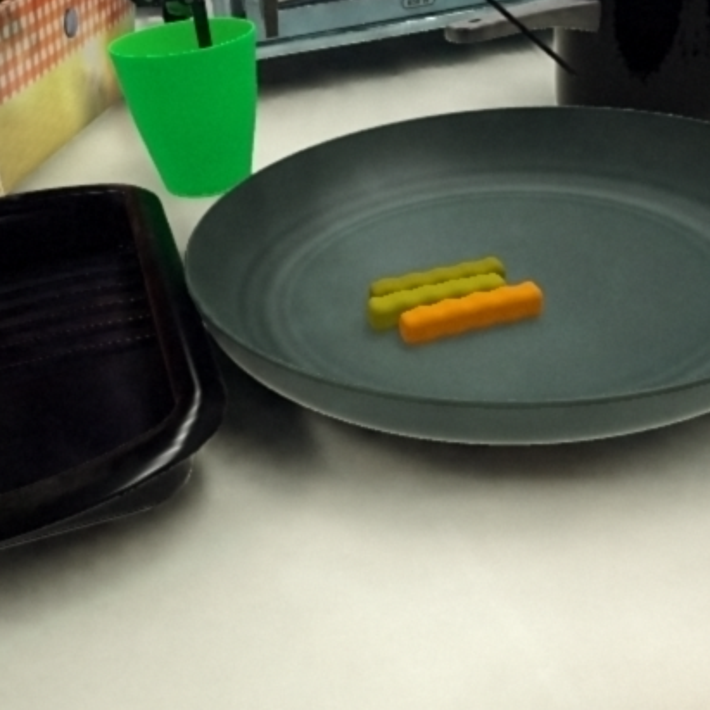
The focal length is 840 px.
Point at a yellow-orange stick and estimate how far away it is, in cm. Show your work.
Location: (418, 327)
Edge pixels: (400, 329), (542, 295)
Size in the image = sqrt((542 - 400)^2 + (329 - 295)^2) = 146 px
Actual size: about 5.4 cm
Depth = focal length * actual size / size in the image = 840 * 5.4 / 146 = 31.1 cm
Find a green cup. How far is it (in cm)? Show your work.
Location: (199, 145)
Edge pixels: (181, 21), (186, 196)
Size in the image = sqrt((186 - 181)^2 + (196 - 21)^2) = 175 px
Actual size: about 10.1 cm
Depth = focal length * actual size / size in the image = 840 * 10.1 / 175 = 48.5 cm
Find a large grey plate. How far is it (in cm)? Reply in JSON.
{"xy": [633, 206], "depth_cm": 37.9}
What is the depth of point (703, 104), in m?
0.442
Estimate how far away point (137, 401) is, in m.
0.310
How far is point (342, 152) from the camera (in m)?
0.412
